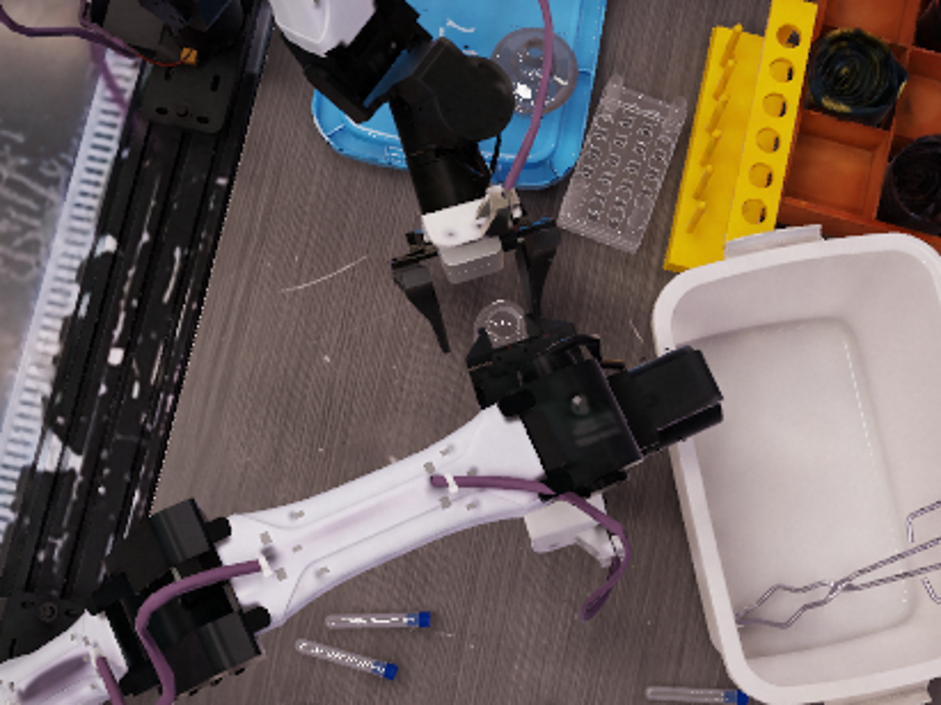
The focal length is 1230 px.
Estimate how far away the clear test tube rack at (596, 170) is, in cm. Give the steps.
Physical size ≈ 13.6 cm
Opposite edges: (595, 239), (647, 96)
Size in the image = √((647 - 595)² + (239 - 96)²) = 152 px
Distance from the camera = focal length × physical size / size in the image = 1230 × 13.6 / 152 = 110.1 cm
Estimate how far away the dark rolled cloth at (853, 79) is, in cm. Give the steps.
Physical size ≈ 8.1 cm
Opposite edges: (843, 118), (867, 30)
Size in the image = √((867 - 843)² + (118 - 30)²) = 91 px
Distance from the camera = focal length × physical size / size in the image = 1230 × 8.1 / 91 = 109.5 cm
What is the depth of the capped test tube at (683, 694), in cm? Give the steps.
Physical size ≈ 7.8 cm
Opposite edges: (646, 692), (736, 697)
Size in the image = √((736 - 646)² + (697 - 692)²) = 90 px
Distance from the camera = focal length × physical size / size in the image = 1230 × 7.8 / 90 = 106.6 cm
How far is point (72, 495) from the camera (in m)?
1.030
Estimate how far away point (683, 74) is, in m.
1.130
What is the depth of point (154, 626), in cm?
69.0
